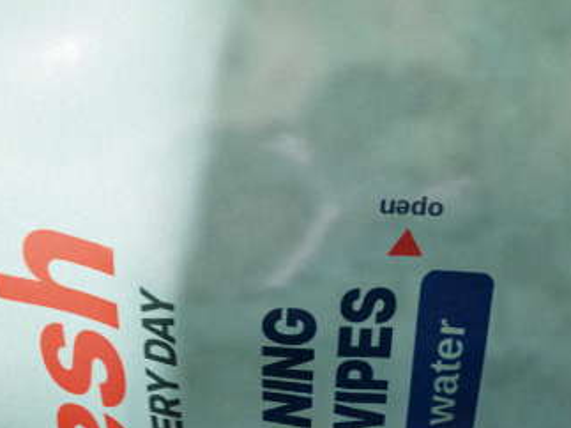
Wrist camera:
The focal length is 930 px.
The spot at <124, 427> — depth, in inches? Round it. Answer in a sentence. The spot at <124, 427> sits 3 in from the camera.
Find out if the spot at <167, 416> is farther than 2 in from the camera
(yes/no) Yes
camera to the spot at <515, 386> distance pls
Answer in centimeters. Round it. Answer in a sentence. Measured from the camera, the spot at <515, 386> is 6 cm away.
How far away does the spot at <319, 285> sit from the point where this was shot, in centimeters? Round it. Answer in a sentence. The spot at <319, 285> has a depth from the camera of 6 cm.
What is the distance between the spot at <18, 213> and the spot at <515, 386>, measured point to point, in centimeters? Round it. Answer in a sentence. Measured point to point, the spot at <18, 213> and the spot at <515, 386> are 4 cm apart.
